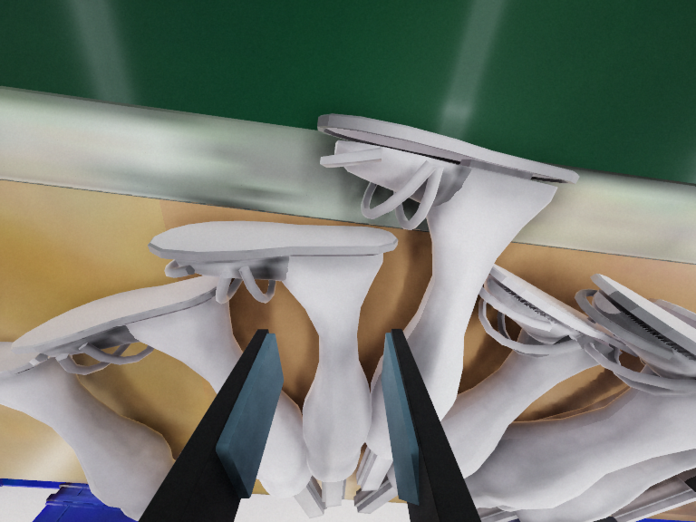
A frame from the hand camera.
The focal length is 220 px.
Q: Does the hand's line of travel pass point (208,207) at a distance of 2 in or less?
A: no
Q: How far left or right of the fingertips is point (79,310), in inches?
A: left 5.0 in
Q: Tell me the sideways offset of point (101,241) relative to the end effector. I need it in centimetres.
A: left 11.6 cm
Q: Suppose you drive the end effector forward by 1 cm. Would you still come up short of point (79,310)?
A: yes
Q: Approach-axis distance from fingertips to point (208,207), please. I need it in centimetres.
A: 3.6 cm
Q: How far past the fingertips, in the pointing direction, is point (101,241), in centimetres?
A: 3.7 cm
